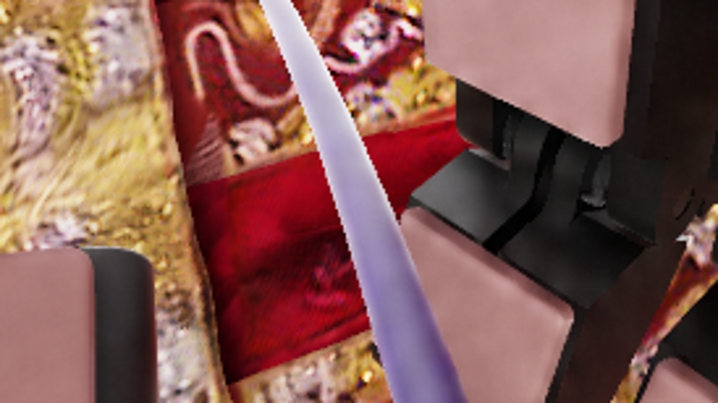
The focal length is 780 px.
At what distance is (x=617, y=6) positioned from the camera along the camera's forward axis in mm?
59

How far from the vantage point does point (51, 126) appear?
31.9cm

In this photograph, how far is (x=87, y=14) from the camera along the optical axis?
32.9 centimetres

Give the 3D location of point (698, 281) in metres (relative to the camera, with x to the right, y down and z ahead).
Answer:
(0.145, 0.033, 0.332)

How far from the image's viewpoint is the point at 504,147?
0.092 meters

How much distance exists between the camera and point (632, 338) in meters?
0.091

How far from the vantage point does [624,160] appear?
0.077 m

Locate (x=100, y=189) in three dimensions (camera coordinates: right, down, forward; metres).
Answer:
(-0.095, -0.006, 0.298)

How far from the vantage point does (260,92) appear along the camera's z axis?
0.339 m

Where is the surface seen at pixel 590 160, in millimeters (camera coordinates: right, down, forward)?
(25, -5, 83)

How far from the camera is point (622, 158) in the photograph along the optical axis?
0.077 meters

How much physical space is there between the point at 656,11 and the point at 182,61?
298 mm

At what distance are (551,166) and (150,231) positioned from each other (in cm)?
23.5

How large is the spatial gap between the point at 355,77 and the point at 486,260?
0.268m

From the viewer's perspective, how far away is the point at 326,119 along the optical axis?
0.271 ft

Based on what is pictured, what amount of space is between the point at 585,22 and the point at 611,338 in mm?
39
